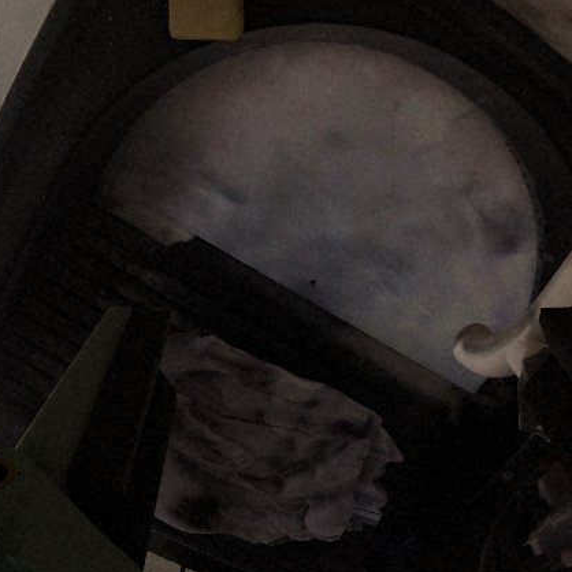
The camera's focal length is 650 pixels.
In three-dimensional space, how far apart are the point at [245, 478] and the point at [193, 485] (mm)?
about 44 mm

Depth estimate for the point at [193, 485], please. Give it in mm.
about 533 mm

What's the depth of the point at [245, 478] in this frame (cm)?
about 53.7 cm

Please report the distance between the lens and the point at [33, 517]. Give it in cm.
about 6.4 cm

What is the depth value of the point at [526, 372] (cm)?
about 20.0 cm

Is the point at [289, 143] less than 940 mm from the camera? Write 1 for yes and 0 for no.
1

